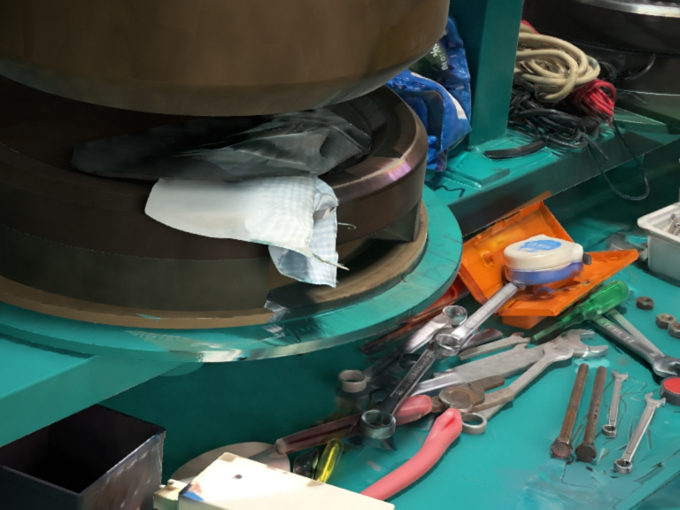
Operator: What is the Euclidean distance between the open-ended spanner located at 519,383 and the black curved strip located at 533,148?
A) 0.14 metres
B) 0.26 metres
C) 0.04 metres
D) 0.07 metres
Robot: B
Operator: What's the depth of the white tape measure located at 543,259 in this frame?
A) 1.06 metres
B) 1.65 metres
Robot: B
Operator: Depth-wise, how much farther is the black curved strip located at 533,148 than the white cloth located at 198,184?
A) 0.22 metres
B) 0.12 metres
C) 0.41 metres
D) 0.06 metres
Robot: C
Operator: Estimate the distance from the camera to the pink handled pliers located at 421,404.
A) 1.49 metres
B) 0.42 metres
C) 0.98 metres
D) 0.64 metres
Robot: A
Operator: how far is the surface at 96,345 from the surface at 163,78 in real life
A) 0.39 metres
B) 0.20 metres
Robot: B
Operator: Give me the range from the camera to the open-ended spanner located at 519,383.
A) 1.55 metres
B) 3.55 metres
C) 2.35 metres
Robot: A
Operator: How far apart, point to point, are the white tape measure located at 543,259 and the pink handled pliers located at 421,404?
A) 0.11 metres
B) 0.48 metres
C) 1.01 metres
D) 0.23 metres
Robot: D
